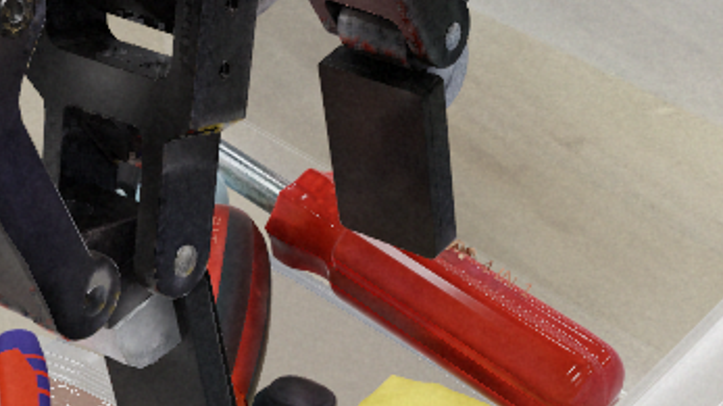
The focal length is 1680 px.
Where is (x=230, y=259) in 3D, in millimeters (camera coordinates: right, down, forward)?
(-32, 14, 415)

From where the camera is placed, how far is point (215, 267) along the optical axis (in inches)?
16.20

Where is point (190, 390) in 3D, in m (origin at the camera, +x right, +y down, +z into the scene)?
(-0.026, 0.029, 0.262)

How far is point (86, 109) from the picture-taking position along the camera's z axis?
0.785ft

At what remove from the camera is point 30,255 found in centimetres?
21.4

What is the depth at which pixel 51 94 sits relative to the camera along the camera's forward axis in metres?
0.243

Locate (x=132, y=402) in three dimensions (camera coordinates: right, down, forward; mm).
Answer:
(-37, 33, 275)

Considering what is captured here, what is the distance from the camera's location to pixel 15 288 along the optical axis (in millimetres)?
221

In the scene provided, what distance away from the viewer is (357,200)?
31.1 centimetres

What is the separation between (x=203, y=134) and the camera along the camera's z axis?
0.777 ft

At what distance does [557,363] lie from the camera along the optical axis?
0.389m

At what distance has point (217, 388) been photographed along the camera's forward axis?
0.262 m
